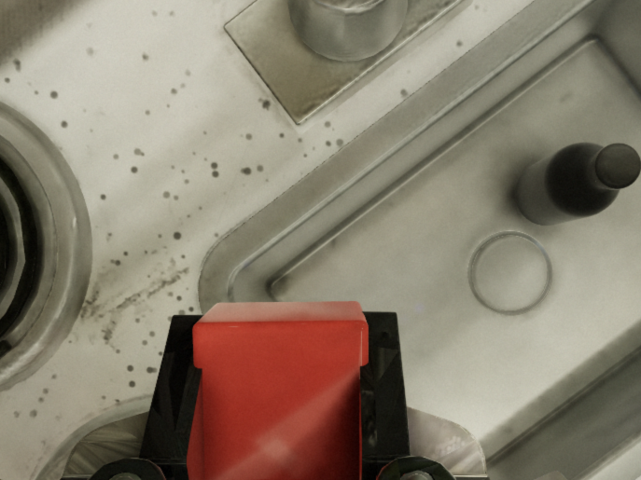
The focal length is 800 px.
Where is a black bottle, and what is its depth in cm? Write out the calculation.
Location: (576, 177)
Edges: (561, 148), (595, 215)
Apparent span = √((595 - 561)² + (215 - 148)²) = 75 px
Actual span ≈ 3.1 cm
Distance = focal length · actual span / apparent span = 800 · 3.1 / 75 = 33.1 cm
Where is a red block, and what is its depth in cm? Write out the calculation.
Location: (273, 435)
Edges: (202, 395), (359, 393)
Apparent span = √((359 - 202)² + (395 - 393)²) = 157 px
Actual span ≈ 2.7 cm
Distance = focal length · actual span / apparent span = 800 · 2.7 / 157 = 13.8 cm
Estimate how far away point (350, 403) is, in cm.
13.8
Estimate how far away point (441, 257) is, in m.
0.405
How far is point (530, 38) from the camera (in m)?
0.330
